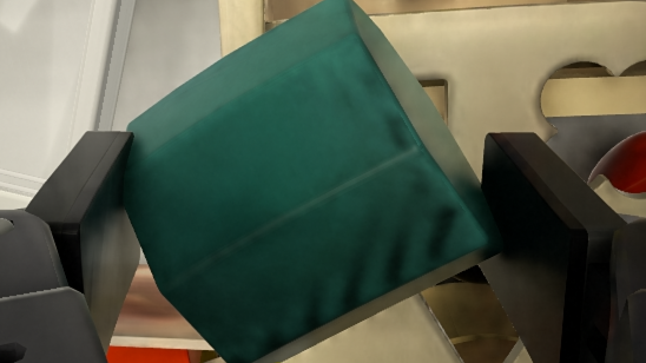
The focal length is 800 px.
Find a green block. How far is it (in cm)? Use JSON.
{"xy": [303, 205], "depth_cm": 9.9}
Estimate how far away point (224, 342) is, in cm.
10.9
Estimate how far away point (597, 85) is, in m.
0.210
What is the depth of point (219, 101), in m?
0.109
